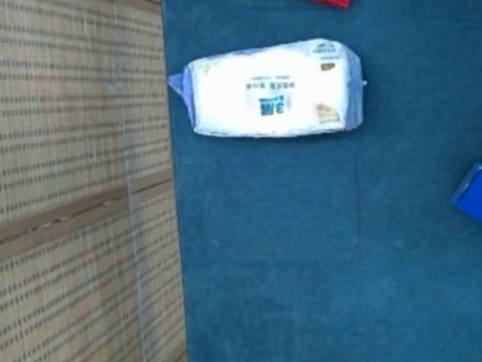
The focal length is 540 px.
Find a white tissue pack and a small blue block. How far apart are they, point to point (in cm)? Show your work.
White tissue pack: at (321, 68), depth ~ 66.7 cm
Small blue block: at (475, 194), depth ~ 67.6 cm
Gap in the image plane ~ 25.1 cm
Depth gap = 67.6 - 66.7 = 0.9 cm
Distance = sqrt(gap in the image plane**2 + depth gap**2) = sqrt(25.1**2 + 0.9**2) = 25.1 cm
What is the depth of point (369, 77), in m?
0.75
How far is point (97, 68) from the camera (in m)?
1.20
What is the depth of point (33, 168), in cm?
98.7
